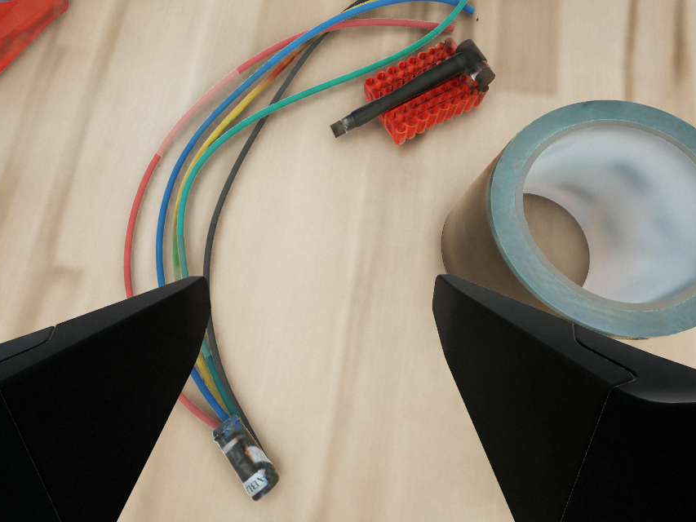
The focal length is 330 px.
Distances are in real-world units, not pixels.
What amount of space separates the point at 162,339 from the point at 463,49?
0.242 meters

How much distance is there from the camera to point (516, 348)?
0.054m

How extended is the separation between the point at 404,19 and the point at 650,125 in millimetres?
176

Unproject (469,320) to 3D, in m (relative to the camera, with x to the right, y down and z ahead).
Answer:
(0.024, 0.012, 0.068)

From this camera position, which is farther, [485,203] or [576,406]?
[485,203]

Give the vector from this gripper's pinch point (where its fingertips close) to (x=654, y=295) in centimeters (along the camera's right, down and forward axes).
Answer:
(13.7, 0.4, 5.6)

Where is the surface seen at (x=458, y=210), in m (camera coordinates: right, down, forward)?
(0.062, -0.029, 0.191)

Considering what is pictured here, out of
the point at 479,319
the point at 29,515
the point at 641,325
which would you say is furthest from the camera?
the point at 641,325

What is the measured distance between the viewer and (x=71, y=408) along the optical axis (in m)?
0.045

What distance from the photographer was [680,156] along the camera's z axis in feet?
0.485

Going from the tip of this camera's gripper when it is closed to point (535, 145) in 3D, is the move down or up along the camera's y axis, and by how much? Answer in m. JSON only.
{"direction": "up", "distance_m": 0.061}

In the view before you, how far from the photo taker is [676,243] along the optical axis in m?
0.158

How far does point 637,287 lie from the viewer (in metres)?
0.165

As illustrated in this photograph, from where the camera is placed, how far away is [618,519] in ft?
0.127

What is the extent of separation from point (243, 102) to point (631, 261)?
258 mm

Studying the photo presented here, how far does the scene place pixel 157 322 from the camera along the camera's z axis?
2.46 inches

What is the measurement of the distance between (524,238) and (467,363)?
88 mm

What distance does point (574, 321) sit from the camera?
134 millimetres

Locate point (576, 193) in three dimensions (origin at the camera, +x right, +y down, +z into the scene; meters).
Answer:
(0.136, -0.041, 0.205)

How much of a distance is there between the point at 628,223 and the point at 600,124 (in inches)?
2.65

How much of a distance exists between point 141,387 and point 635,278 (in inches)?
8.41

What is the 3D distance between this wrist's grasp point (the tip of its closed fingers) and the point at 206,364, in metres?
0.150

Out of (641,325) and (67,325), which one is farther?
(641,325)

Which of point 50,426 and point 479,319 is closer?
point 50,426

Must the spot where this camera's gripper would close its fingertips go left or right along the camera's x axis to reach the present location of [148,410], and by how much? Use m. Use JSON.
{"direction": "left", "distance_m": 0.031}

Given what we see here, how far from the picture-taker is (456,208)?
7.80 inches

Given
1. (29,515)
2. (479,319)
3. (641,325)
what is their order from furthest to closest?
(641,325), (479,319), (29,515)
